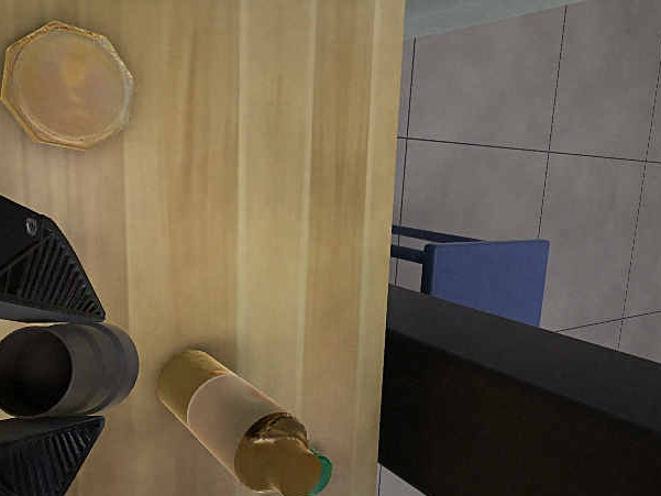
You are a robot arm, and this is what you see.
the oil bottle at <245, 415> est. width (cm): 4
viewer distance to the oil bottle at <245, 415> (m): 0.31
